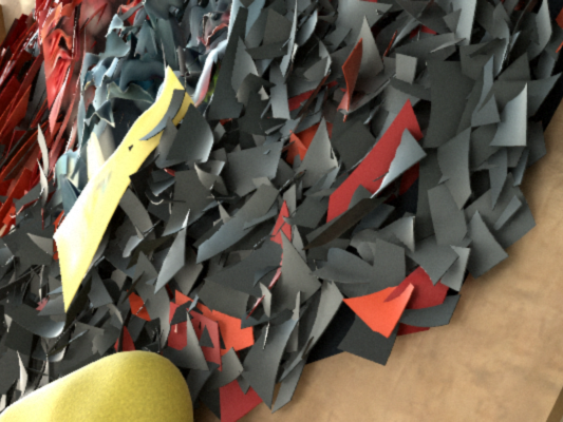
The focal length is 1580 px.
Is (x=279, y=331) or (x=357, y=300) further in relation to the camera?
(x=279, y=331)

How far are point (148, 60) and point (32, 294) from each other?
0.389 m

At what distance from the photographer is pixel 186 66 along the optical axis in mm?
2261

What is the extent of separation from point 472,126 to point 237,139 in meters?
0.415

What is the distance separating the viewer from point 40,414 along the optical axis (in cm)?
190.4

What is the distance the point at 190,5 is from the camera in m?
2.313

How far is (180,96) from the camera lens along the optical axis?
207.9 centimetres

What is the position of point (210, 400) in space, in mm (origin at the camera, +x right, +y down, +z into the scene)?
(-86, 230, 1917)

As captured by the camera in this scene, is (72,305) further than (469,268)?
Yes

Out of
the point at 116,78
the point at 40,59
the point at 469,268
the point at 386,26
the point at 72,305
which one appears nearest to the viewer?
the point at 469,268

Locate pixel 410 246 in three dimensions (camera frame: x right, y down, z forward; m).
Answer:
(0.139, 0.038, 1.705)

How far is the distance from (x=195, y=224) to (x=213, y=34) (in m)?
0.355

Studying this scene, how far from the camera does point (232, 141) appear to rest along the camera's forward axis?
6.665 feet

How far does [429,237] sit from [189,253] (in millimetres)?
408

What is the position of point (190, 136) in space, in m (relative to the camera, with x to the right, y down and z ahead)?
(-0.118, -0.097, 2.049)

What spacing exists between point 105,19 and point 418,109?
0.877m

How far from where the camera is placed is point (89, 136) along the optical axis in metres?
2.384

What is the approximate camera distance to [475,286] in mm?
1669

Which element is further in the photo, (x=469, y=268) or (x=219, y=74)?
(x=219, y=74)

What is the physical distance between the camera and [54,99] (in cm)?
253.1

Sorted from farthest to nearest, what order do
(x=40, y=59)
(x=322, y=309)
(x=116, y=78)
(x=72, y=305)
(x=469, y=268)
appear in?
1. (x=40, y=59)
2. (x=116, y=78)
3. (x=72, y=305)
4. (x=322, y=309)
5. (x=469, y=268)

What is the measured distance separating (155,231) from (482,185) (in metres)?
0.532

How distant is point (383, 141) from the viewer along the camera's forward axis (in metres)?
1.792
